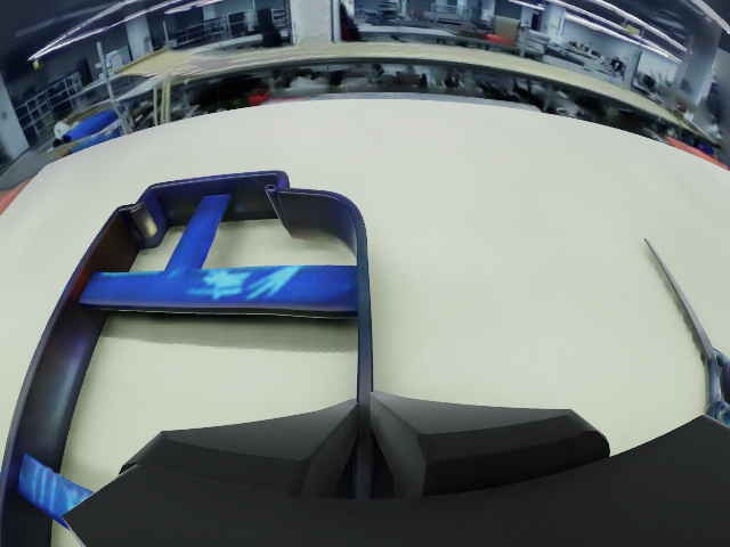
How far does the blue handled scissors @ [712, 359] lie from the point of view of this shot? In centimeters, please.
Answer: 10.5 cm
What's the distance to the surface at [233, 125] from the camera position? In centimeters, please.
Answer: 29.2 cm
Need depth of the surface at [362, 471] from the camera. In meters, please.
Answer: 0.070 m
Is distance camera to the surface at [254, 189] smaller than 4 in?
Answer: no
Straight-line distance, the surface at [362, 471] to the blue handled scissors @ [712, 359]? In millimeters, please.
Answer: 217 mm
